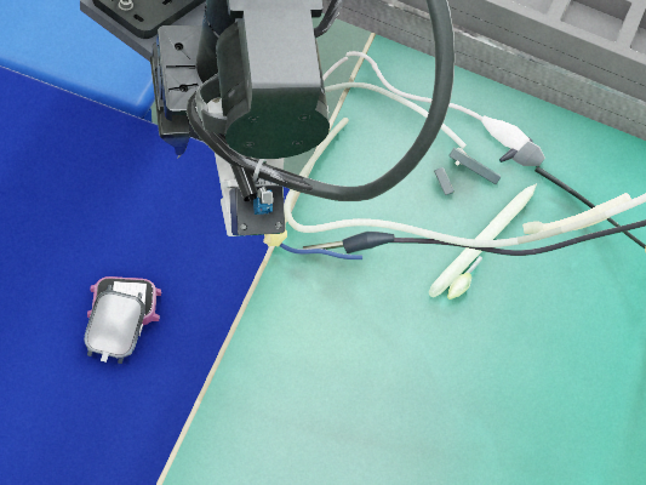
How far away does the pale green stick at x=436, y=287 sit from the point where this was shot? Answer in a sentence. -> It's 86.5 cm away.
Say the depth of the dark grey foam tray at x=561, y=85. Tell me briefly. -> Looks like 98.9 cm.
What's nearer the camera in this picture, the watch at x=119, y=319 or the surface at x=52, y=101? Answer in a sentence. -> That's the watch at x=119, y=319.
What depth does the camera see the black cable at x=553, y=178 at? Answer in a sentence. -> The camera is 94.8 cm from the black cable at x=553, y=178.
For this image, determine the depth of the surface at x=23, y=147. Answer in a sentence. -> It's roughly 102.9 cm from the lens.
